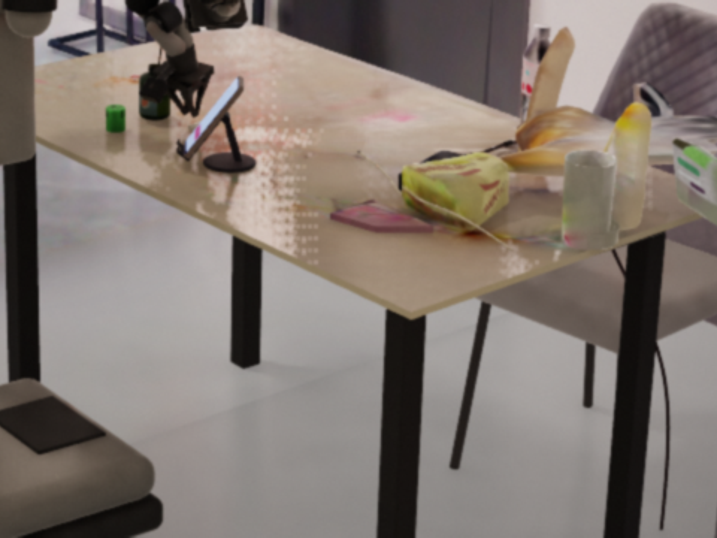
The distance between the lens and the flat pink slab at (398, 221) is 13.4 ft.
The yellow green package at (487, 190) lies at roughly 13.5 ft from the camera.
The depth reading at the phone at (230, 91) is 14.1 ft.
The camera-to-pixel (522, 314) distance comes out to 15.2 ft.
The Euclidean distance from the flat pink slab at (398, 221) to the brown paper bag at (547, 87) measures 1.5 ft.
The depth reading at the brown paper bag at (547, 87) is 14.3 ft.
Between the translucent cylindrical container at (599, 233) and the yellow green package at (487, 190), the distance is 0.8 ft.
